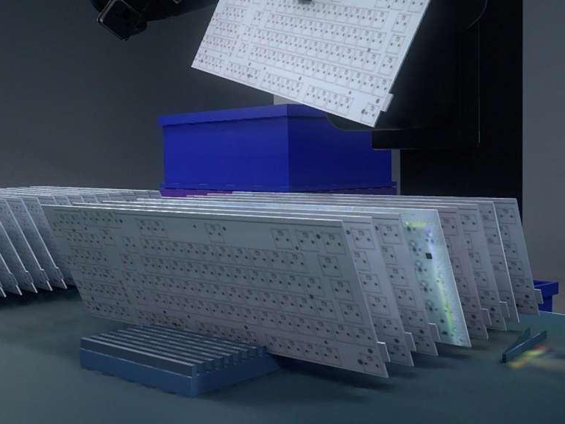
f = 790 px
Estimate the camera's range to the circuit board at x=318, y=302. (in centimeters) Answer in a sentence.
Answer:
It's about 56.9cm away.
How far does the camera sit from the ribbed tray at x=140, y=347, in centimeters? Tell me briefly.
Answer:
Depth: 64.0cm.
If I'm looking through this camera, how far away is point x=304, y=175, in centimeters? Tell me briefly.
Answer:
Looks like 244.1cm.
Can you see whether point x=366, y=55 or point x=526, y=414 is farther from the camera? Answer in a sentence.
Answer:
Point x=366, y=55 is farther.
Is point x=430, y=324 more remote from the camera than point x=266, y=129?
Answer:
nope
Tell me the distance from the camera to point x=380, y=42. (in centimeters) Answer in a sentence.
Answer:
I'd say 67.0cm.
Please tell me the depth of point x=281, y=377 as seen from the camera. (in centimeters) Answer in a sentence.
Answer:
It's about 62.8cm away.
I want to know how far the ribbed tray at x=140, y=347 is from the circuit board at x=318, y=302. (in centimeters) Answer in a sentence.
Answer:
They're about 16.3cm apart.
